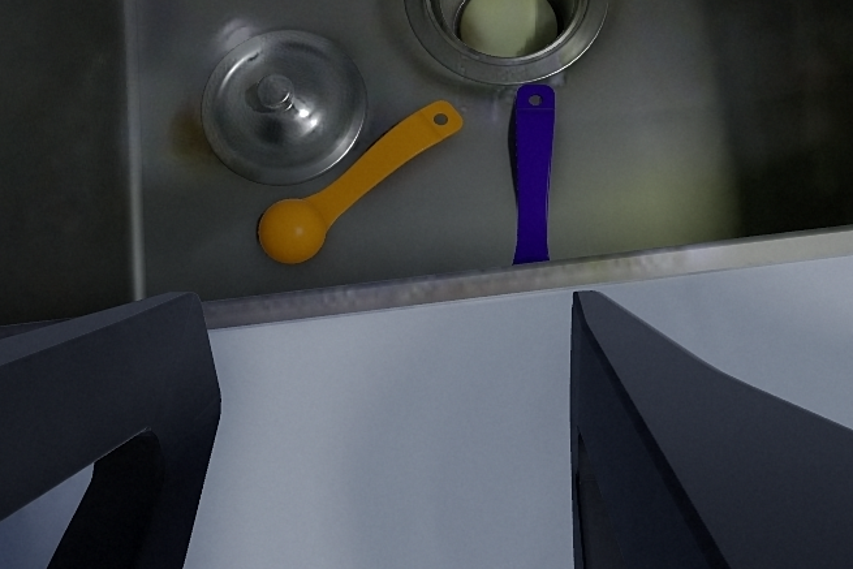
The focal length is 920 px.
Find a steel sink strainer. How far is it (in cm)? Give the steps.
Pixel: (263, 121)
Endpoints: (225, 166), (342, 49)
Span in pixels = sqrt((342 - 225)^2 + (166 - 49)^2) = 165 px
Physical span ≈ 7.8 cm
Depth = focal length * physical span / span in pixels = 920 * 7.8 / 165 = 43.5 cm
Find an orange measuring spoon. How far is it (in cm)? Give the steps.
Pixel: (302, 231)
Endpoints: (264, 249), (460, 118)
Span in pixels = sqrt((460 - 264)^2 + (249 - 118)^2) = 236 px
Physical span ≈ 10.8 cm
Depth = focal length * physical span / span in pixels = 920 * 10.8 / 236 = 42.1 cm
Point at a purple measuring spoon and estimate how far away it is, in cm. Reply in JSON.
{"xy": [531, 168], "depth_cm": 42.1}
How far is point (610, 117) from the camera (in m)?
0.43
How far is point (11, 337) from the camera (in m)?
0.07
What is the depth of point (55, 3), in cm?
37.3
